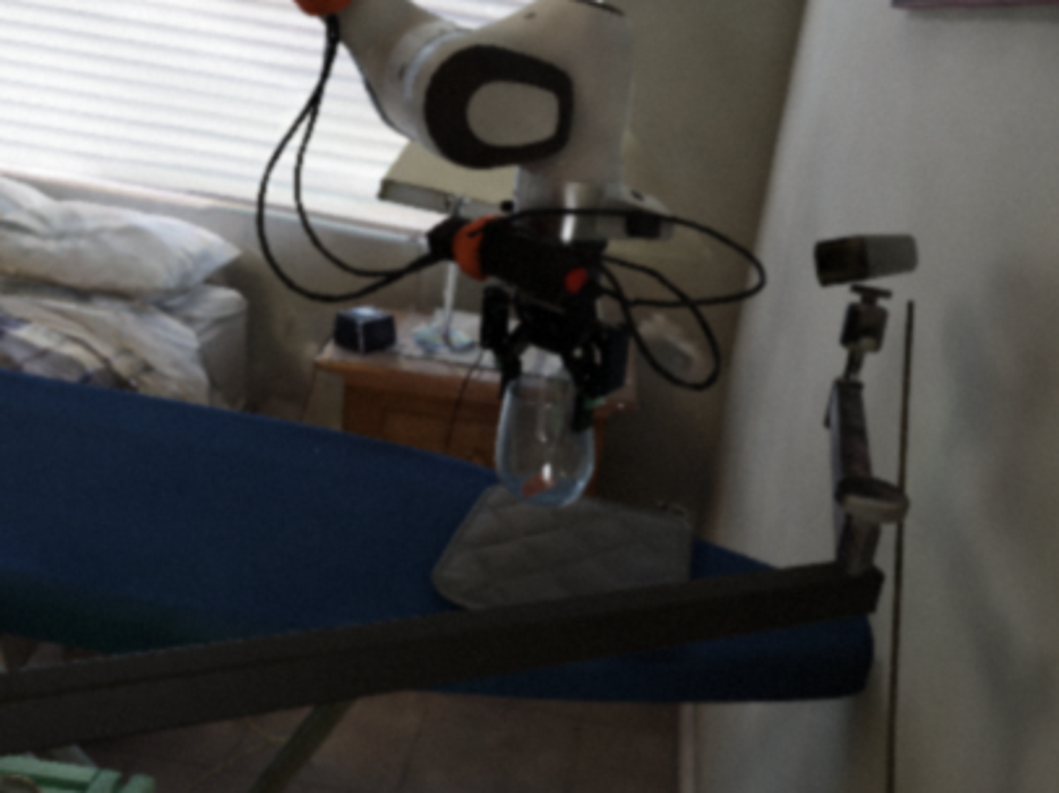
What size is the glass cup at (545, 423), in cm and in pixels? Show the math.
True size ≈ 12.5 cm
Endpoints: (545, 373), (545, 508)
Apparent size = 508 − 373 = 135 px
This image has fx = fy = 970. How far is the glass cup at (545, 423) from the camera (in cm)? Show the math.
Distance = focal length × true size ÷ apparent size = 970 × 12.5 ÷ 135 = 89.8 cm
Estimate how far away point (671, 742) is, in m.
2.002
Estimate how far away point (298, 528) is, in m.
0.881
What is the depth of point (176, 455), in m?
0.969
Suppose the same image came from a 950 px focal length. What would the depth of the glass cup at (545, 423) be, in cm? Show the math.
Distance = focal length × true size ÷ apparent size = 950 × 12.5 ÷ 135 = 88.0 cm
